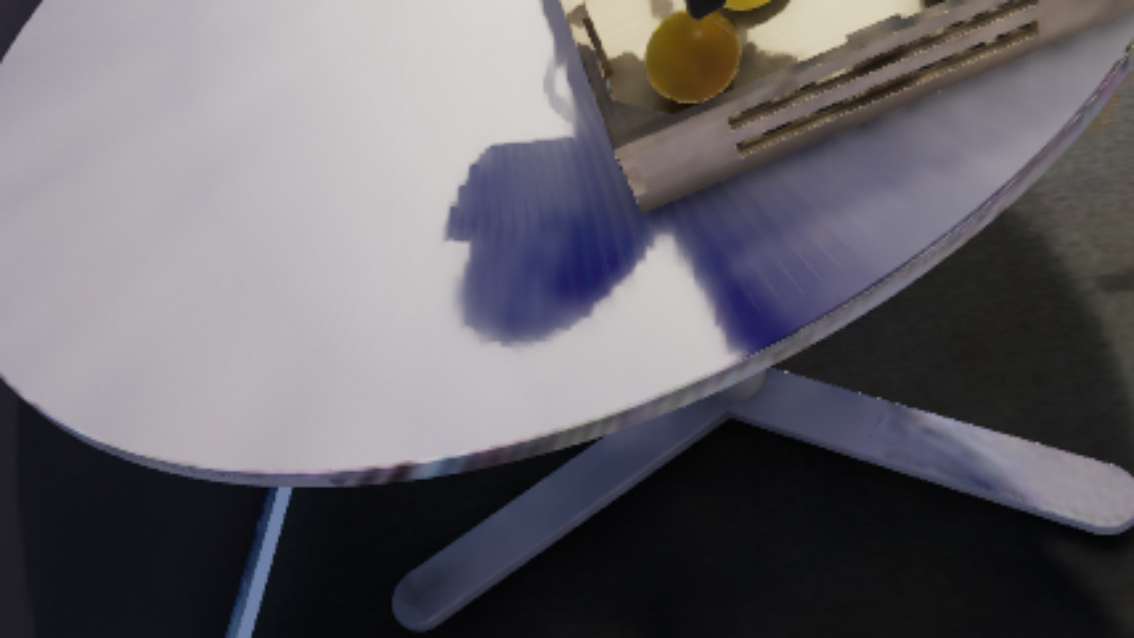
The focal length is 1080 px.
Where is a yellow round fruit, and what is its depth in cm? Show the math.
Pixel: (690, 54)
Endpoints: (646, 52), (739, 60)
Size in pixels = sqrt((739 - 646)^2 + (60 - 52)^2) = 93 px
True size: about 5.4 cm
Distance from the camera = focal length * true size / size in pixels = 1080 * 5.4 / 93 = 62.7 cm
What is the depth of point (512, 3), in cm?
78.6
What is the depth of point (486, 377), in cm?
57.0
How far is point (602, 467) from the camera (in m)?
1.367
